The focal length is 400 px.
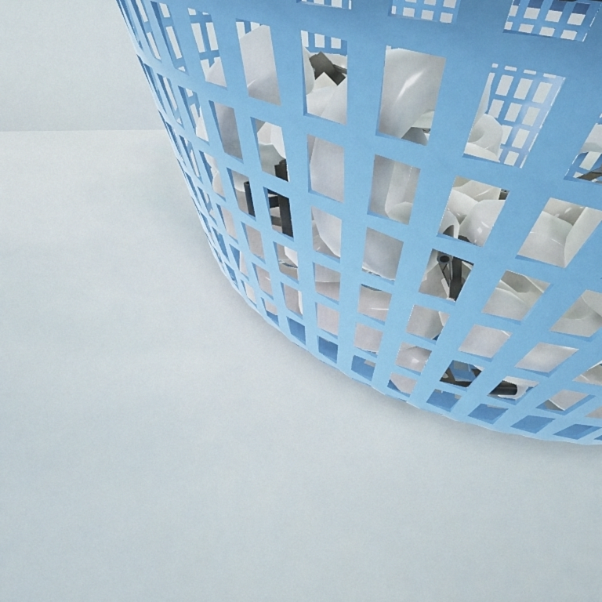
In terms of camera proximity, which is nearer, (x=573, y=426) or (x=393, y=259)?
(x=393, y=259)

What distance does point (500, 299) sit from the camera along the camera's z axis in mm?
74

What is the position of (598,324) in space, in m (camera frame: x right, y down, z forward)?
(0.056, 0.004, 0.075)

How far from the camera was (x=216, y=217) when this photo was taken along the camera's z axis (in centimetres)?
9.7

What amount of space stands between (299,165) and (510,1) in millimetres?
32

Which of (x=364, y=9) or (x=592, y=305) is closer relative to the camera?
(x=364, y=9)

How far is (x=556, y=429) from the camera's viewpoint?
8.6 centimetres

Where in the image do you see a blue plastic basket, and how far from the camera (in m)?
(468, 71), 0.040 m

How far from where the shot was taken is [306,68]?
0.075m

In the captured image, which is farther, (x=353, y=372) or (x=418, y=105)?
(x=353, y=372)

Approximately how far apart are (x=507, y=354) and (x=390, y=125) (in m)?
0.043

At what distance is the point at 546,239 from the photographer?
87 mm

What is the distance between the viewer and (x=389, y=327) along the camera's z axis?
7.6 centimetres

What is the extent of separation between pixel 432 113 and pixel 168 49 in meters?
0.047

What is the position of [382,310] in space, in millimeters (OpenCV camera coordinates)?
(18, 2, 87)

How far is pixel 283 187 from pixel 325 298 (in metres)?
0.025

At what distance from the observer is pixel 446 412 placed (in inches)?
3.62

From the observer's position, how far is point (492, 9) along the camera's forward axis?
35 millimetres
